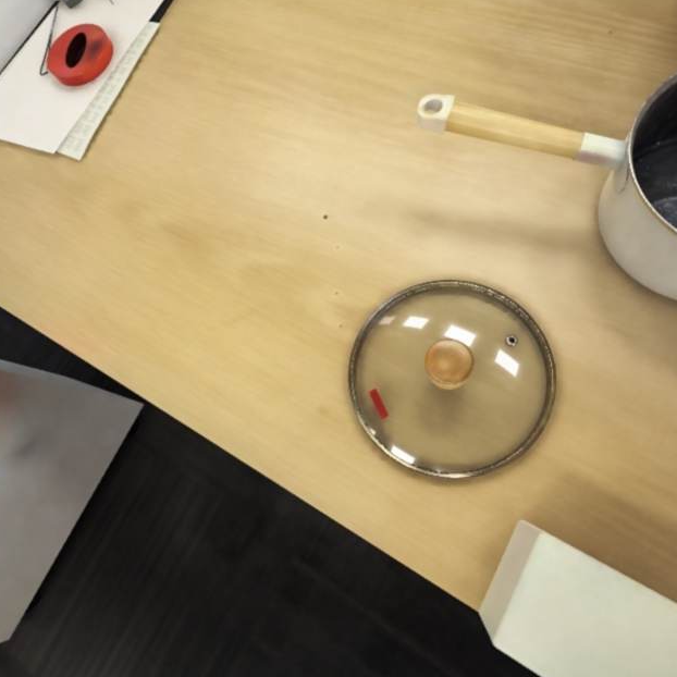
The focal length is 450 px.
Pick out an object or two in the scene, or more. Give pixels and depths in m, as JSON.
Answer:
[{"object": "white pot", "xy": [628, 198], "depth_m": 0.326}, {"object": "red tape roll", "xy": [94, 53], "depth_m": 0.566}, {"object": "printed paper sheet", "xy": [90, 118], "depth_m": 0.558}, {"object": "glass pot lid", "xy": [471, 413], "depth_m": 0.349}]

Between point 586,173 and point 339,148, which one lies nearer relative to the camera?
point 586,173

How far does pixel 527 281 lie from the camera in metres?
0.390

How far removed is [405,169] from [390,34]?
178mm

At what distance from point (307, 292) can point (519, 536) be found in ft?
0.876

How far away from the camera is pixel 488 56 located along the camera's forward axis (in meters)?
0.465

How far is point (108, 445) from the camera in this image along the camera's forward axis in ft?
3.893

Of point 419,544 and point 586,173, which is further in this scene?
point 586,173

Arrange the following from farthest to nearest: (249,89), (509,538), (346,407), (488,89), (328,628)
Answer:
1. (328,628)
2. (249,89)
3. (488,89)
4. (346,407)
5. (509,538)

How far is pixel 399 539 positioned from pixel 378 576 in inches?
31.76

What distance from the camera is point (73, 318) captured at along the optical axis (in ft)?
1.584

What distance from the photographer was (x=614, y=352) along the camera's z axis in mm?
360

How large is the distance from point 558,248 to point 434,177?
133 millimetres

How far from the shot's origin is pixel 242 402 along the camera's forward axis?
0.415 meters

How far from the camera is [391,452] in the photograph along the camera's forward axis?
0.363m

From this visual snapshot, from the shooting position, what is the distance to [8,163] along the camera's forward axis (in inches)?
22.61

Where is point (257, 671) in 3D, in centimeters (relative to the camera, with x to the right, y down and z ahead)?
(-18.9, 77.4, 105.2)

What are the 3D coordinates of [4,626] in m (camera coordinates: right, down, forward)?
(-0.821, 0.709, 1.111)
